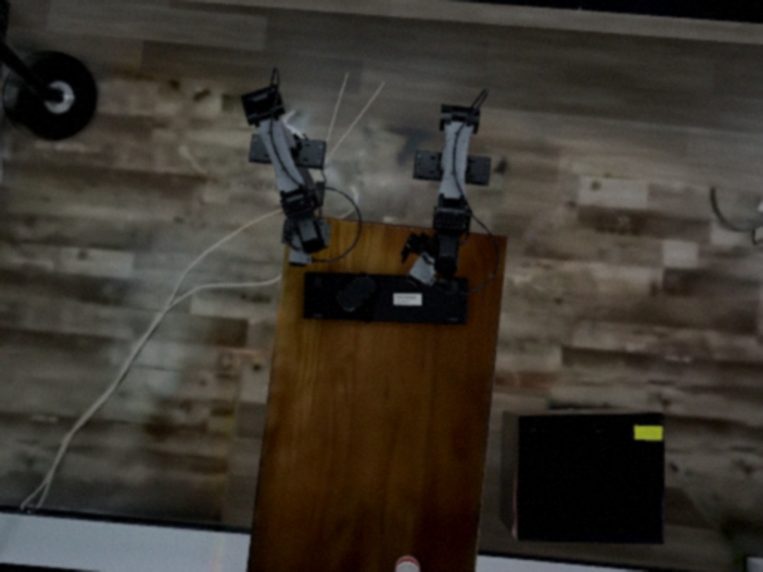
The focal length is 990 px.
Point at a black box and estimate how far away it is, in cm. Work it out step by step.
Position in the image: (611, 496)
Opposite edges: (581, 410), (581, 541)
Apparent size = 541 - 410 = 131 px
Real size ~ 38.5 cm
Depth = focal length * real size / apparent size = 990 * 38.5 / 131 = 291.0 cm
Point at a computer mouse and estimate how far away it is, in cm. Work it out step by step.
Position in the image: (352, 298)
Opposite edges: (340, 305), (372, 278)
Apparent size = sqrt((372 - 340)**2 + (305 - 278)**2) = 42 px
Real size ~ 11.2 cm
Depth = focal length * real size / apparent size = 990 * 11.2 / 42 = 264.0 cm
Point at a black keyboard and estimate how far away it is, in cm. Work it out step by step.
Position in the image: (416, 307)
Opposite edges: (304, 293), (467, 305)
Apparent size = sqrt((467 - 304)**2 + (305 - 293)**2) = 163 px
Real size ~ 44.3 cm
Depth = focal length * real size / apparent size = 990 * 44.3 / 163 = 269.1 cm
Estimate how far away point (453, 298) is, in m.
2.677
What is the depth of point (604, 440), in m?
2.901
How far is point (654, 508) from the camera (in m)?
2.873
